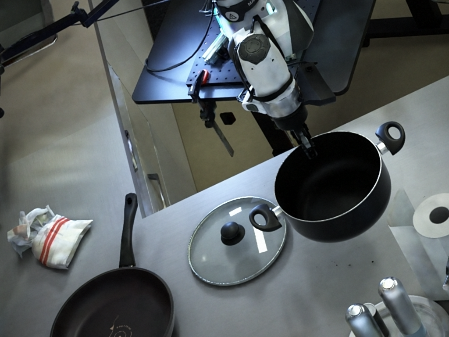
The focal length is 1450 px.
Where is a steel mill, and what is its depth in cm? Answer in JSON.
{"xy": [400, 298], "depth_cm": 283.2}
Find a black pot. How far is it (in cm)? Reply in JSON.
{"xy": [336, 213], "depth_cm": 315.5}
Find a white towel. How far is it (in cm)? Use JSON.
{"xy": [46, 238], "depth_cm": 355.9}
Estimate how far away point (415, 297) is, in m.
3.036
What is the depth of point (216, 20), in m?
3.767
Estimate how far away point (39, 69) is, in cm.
405.7
